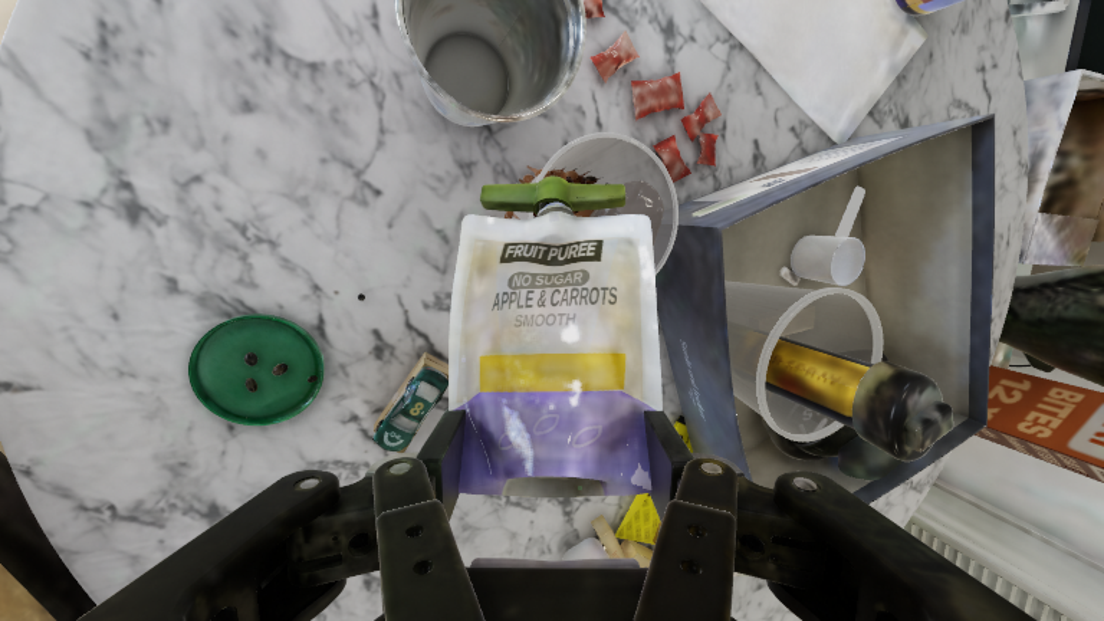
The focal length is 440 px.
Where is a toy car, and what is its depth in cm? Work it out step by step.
Position in the image: (433, 388)
Endpoints: (382, 449), (439, 370)
Apparent size = √((439 - 382)² + (449 - 370)²) = 97 px
Actual size ≈ 7.3 cm
Distance from the camera = focal length · actual size / apparent size = 440 · 7.3 / 97 = 33.1 cm
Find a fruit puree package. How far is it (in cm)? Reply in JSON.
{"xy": [595, 355], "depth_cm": 14.0}
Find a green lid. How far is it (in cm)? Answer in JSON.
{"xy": [262, 332], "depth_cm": 32.5}
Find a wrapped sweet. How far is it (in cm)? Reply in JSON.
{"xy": [669, 145], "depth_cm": 39.0}
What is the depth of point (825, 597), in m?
0.093
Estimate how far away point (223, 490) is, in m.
0.344
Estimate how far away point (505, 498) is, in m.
0.426
